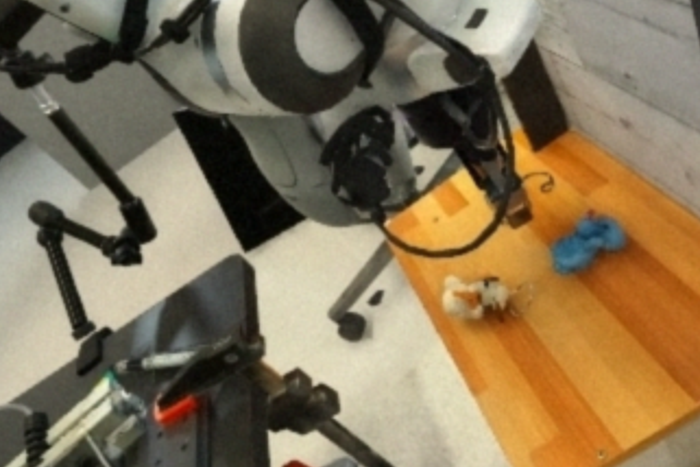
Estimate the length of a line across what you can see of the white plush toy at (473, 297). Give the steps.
True span ≈ 6.1 cm
Opposite edges: (444, 294), (510, 301)
Apparent span = √((510 − 444)² + (301 − 294)²) = 66 px
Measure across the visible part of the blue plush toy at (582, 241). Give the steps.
True span ≈ 6.2 cm
Opposite edges: (554, 257), (616, 224)
Apparent span = √((616 − 554)² + (257 − 224)²) = 70 px
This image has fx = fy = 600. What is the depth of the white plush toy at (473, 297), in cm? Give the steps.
Depth = focal length × true span ÷ apparent span = 600 × 6.1 ÷ 66 = 55.5 cm
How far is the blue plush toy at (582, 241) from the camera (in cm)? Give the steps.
Depth = focal length × true span ÷ apparent span = 600 × 6.2 ÷ 70 = 53.1 cm
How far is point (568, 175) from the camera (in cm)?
64.1
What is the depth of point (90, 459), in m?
0.459
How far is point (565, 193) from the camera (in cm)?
62.6
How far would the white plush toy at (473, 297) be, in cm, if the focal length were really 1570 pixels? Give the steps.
Depth = focal length × true span ÷ apparent span = 1570 × 6.1 ÷ 66 = 145.1 cm
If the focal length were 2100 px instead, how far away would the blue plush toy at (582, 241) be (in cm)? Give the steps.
Depth = focal length × true span ÷ apparent span = 2100 × 6.2 ÷ 70 = 186.0 cm
